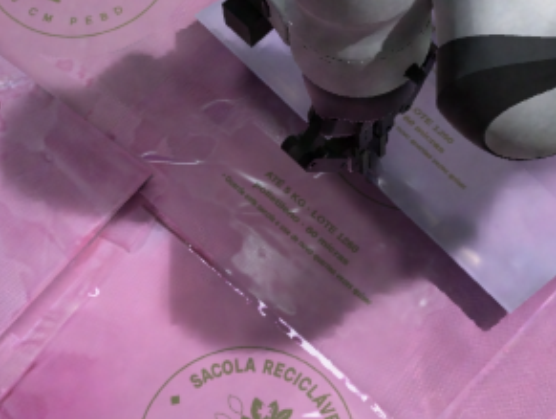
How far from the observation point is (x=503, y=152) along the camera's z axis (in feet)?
3.14

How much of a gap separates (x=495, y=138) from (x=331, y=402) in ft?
1.13

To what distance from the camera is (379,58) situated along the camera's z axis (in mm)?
1031

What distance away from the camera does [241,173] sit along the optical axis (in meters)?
1.30

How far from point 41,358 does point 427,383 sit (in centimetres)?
27.2

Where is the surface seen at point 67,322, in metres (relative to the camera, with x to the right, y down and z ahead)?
(-0.149, 0.080, 1.262)

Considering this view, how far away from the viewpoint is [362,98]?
1.09m

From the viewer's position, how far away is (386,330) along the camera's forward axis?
49.19 inches

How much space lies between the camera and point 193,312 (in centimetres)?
126.2

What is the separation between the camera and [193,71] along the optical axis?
1.33m

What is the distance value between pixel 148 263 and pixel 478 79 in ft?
1.37

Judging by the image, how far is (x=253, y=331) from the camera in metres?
1.25

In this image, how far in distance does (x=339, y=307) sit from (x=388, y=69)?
0.26 m

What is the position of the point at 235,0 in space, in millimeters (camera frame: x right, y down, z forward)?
(-26, -130, 1107)

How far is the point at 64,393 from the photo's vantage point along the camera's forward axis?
4.073 feet

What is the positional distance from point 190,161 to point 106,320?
5.31 inches

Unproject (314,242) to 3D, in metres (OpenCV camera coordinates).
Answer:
(0.026, 0.023, 1.277)
